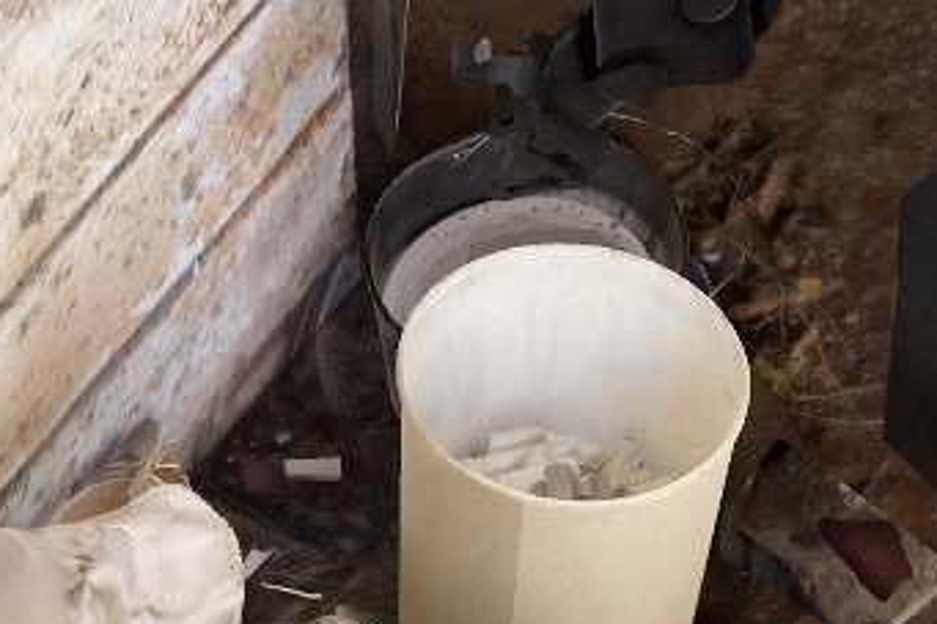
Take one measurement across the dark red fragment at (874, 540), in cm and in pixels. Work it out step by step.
Physical size ≈ 5.1 cm
Edge pixels: (846, 566), (893, 525)
Size in pixels = √((893 - 846)² + (566 - 525)²) = 62 px
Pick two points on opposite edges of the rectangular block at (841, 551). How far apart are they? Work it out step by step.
Physical size ≈ 9.7 cm
Edge pixels: (800, 607), (874, 508)
Size in pixels = √((874 - 800)² + (607 - 508)²) = 124 px
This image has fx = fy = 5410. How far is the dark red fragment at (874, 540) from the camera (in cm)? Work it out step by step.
Distance = focal length × physical size / size in pixels = 5410 × 5.1 / 62 = 445.0 cm
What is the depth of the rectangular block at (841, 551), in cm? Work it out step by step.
Distance = focal length × physical size / size in pixels = 5410 × 9.7 / 124 = 423.2 cm
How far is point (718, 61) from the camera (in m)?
3.936
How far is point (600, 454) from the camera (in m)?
4.168
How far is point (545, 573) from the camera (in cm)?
395.2
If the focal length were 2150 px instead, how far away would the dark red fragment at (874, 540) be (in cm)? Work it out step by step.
Distance = focal length × physical size / size in pixels = 2150 × 5.1 / 62 = 176.9 cm
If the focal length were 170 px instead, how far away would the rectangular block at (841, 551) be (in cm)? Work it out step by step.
Distance = focal length × physical size / size in pixels = 170 × 9.7 / 124 = 13.3 cm
